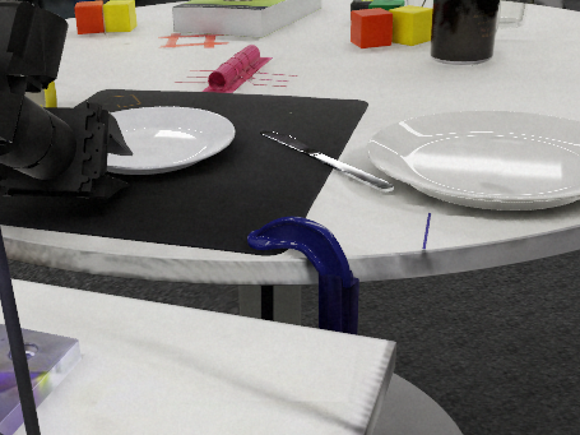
- depth reading for the blue clamp @ (314, 248): 671mm.
- the blue clamp @ (314, 248) → the green thick book @ (230, 4) length: 869mm.
- depth at the pink holder @ (219, 81): 1142mm.
- camera range to the large white plate @ (536, 153): 853mm.
- range the large white plate @ (536, 153) to the spot at pixel (88, 257): 448mm.
- 3D dist the black mug @ (472, 22) to the spot at pixel (149, 139): 508mm.
- lens-to-black mug @ (472, 22) distance: 1176mm.
